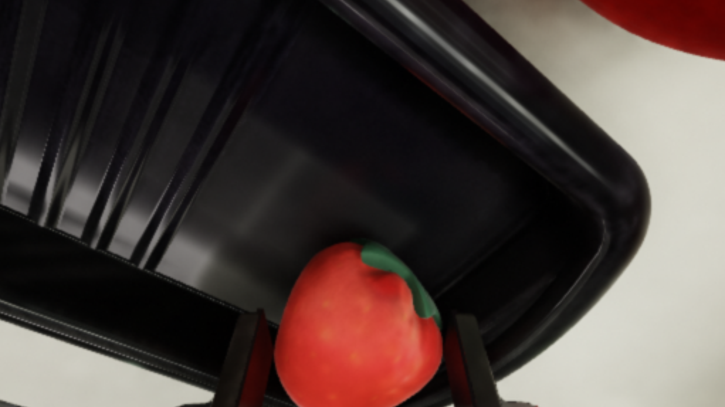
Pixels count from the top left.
The z-distance from the camera to the surface at [60, 287] is five inches.
From where the picture was taken, the toy strawberry near [344, 363] is about four inches away.
Out of the surface at [355, 17] and the surface at [131, 131], closest to the camera is the surface at [355, 17].
In the real scene, the surface at [60, 287] and the toy strawberry near [344, 363] are separated by four inches, point to point.
Given the surface at [688, 169] and the surface at [329, 324], the farther one from the lens is the surface at [688, 169].
Measured from the camera, the surface at [227, 190] is five inches away.
Relative to the camera, the surface at [490, 168] sits at a depth of five inches.
The Euclidean distance from the surface at [131, 131] to the surface at [490, 168] measures four inches.
